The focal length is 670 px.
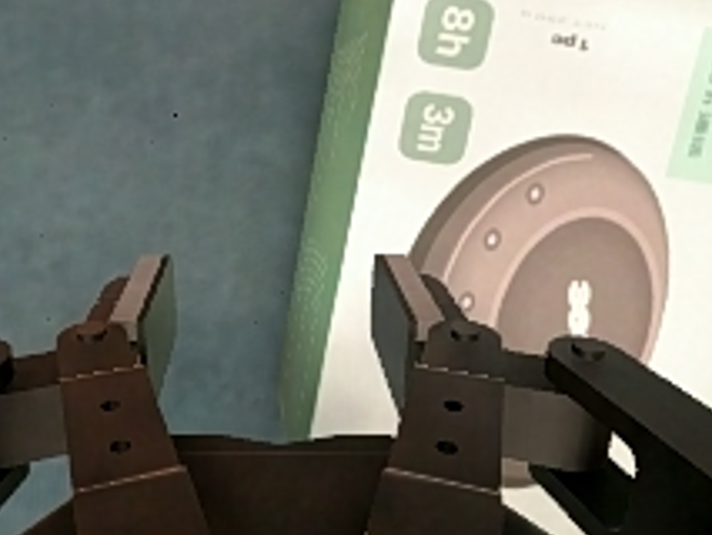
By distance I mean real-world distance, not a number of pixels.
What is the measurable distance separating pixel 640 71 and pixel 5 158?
0.226 metres

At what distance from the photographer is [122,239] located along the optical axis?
10.56 inches

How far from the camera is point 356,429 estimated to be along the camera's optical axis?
19.9 cm

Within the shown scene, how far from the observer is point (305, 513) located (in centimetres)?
7.8

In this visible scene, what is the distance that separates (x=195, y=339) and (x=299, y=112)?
105 mm

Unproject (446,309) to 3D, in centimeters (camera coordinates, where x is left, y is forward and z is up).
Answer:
(-1.7, 14.0, -0.8)

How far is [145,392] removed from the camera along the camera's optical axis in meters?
0.087

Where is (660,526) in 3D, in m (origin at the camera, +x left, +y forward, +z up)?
(-0.039, 0.097, -0.034)

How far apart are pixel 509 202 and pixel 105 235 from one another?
6.48 inches

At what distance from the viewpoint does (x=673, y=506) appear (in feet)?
0.311

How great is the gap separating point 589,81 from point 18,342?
236 millimetres

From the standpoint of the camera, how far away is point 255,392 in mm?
291

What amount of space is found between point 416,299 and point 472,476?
59 millimetres

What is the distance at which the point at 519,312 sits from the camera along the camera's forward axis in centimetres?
19.6

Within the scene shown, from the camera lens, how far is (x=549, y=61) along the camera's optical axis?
0.184 meters

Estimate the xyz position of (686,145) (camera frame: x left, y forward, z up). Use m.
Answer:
(-0.084, 0.193, 0.033)

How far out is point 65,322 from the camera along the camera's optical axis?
271mm

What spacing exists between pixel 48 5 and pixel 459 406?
238 mm
